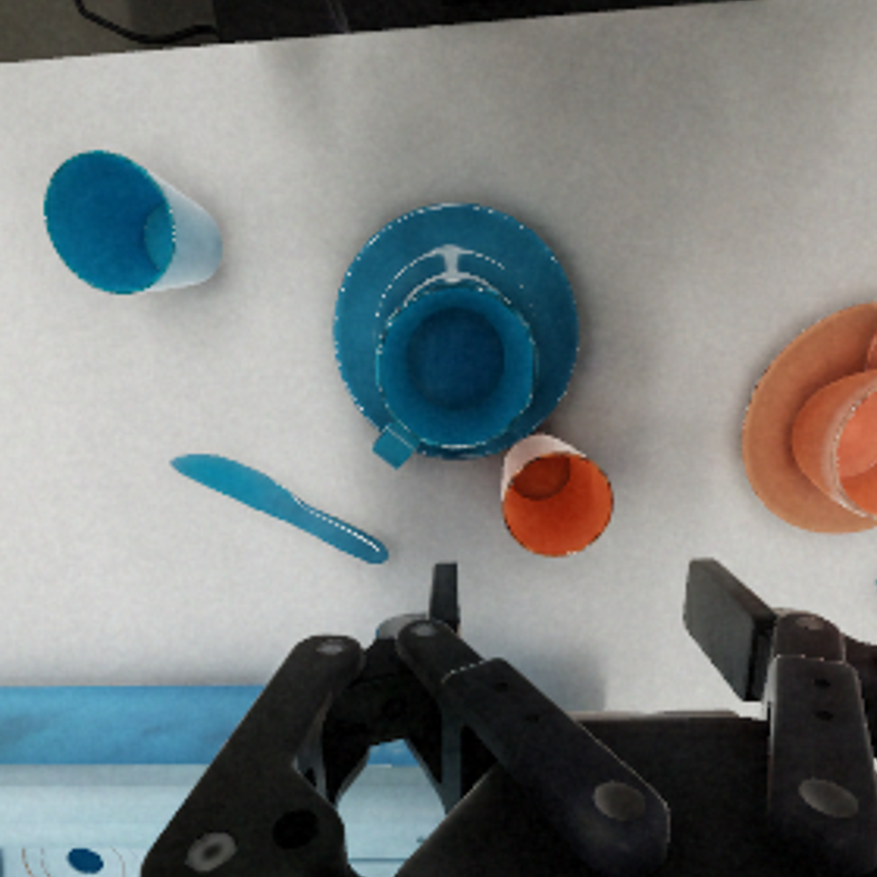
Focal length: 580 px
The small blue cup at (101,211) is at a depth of 20.4 cm.
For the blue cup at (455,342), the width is 5.8 cm.
